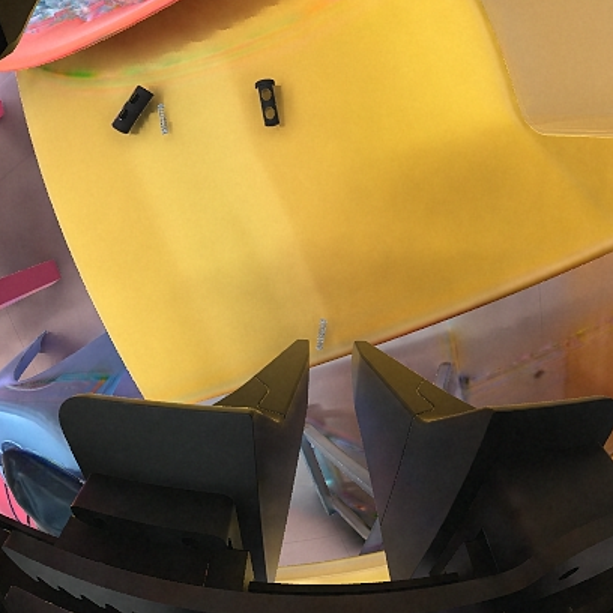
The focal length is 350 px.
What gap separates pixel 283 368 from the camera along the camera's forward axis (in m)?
0.083

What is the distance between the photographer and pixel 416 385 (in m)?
0.074

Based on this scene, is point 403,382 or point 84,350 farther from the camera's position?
point 84,350

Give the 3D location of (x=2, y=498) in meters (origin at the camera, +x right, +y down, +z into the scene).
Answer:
(-0.749, 0.469, 0.528)

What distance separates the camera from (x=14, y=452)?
0.391 m

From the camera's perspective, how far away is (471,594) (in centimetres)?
2.5

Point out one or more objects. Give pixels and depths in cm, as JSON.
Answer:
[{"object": "black plastic barrel", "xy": [128, 110], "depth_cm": 10.1}, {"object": "round coral-pink plate", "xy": [54, 48], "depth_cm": 7.6}, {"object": "black plastic cylinder", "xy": [262, 84], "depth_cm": 10.1}]

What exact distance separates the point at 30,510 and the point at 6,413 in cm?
15.9

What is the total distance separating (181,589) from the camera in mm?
26

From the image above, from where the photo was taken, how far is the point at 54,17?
8.2 cm

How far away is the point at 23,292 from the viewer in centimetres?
50.9

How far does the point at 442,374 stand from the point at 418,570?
0.630 m

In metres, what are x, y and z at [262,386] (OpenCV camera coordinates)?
(-0.009, 0.017, 0.072)

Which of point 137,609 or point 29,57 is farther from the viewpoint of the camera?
point 29,57

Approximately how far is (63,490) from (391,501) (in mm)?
544

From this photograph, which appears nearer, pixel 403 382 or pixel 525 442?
pixel 525 442

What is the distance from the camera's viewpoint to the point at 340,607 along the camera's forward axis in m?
0.025

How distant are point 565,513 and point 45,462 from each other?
0.615 m
